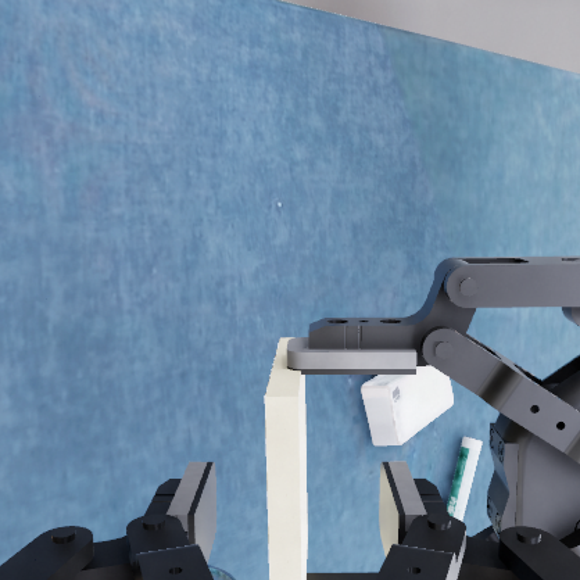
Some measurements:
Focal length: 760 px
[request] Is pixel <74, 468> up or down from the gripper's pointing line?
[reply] Down.
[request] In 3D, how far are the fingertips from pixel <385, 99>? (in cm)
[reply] 41.2 centimeters.
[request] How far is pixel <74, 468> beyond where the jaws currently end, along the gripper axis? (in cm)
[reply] 19.8 centimeters.
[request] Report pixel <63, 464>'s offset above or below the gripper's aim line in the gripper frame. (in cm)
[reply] 6.6 centimeters down.
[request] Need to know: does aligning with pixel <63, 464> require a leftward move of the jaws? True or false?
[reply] True.
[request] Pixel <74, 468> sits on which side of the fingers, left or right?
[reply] Left.
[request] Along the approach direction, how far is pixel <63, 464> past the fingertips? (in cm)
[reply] 19.4 centimeters.
